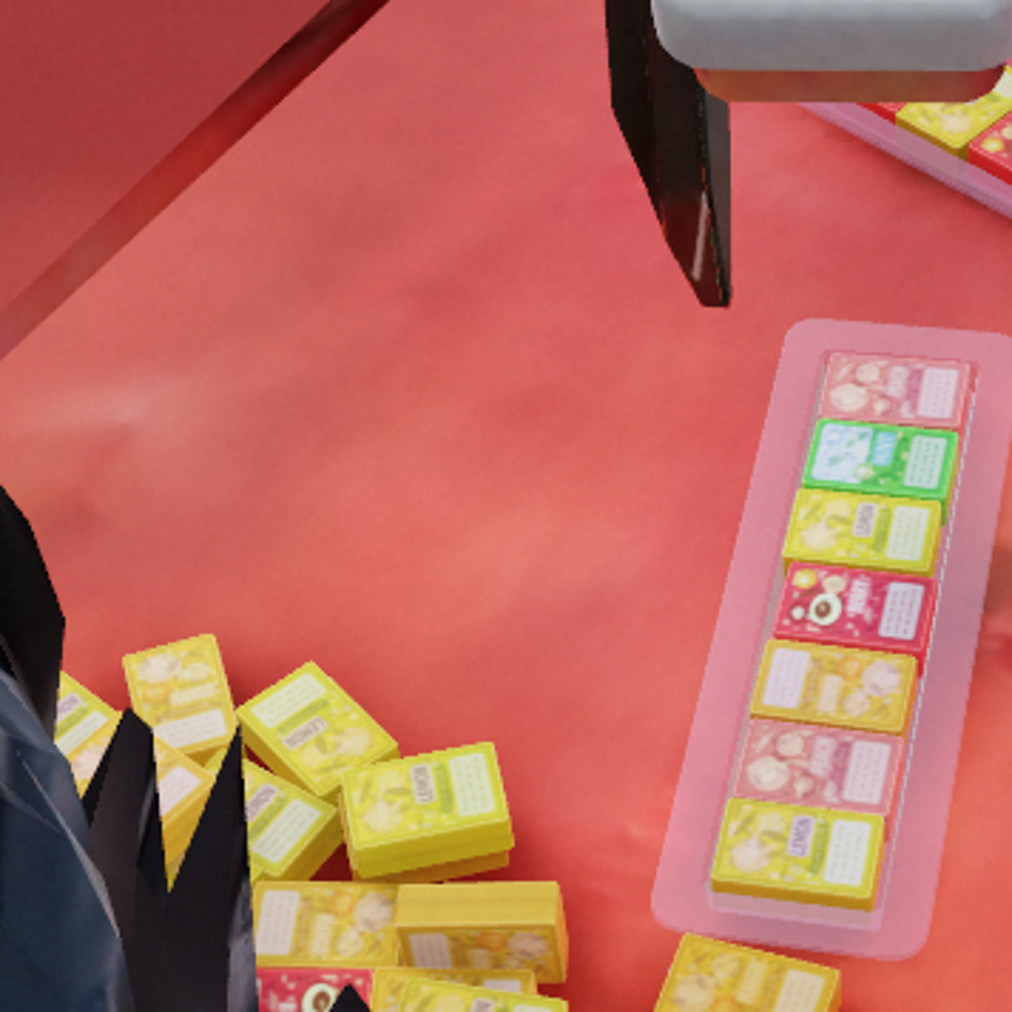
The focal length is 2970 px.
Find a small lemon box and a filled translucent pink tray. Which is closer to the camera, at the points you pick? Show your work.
Small lemon box: pixel (442, 822), depth ≈ 46.7 cm
Filled translucent pink tray: pixel (842, 444), depth ≈ 52.2 cm
Compare the depths: 46.7 < 52.2
Closer: small lemon box
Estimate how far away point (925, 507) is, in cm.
51.0
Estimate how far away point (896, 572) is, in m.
0.502
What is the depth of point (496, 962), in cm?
46.1
